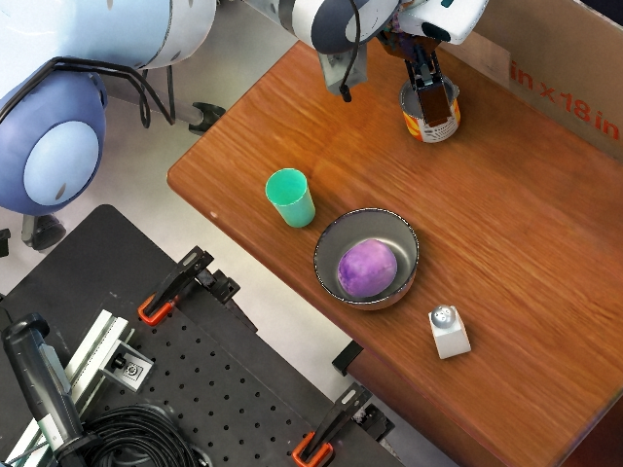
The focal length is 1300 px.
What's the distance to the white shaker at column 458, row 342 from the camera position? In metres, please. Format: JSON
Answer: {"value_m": 1.40}
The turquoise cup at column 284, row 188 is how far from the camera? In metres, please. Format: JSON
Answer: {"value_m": 1.53}
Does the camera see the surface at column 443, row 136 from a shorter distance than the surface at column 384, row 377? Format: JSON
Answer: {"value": true}
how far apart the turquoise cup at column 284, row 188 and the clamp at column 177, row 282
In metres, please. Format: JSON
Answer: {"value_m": 0.17}
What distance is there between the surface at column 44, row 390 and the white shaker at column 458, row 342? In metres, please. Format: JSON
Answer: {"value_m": 0.46}
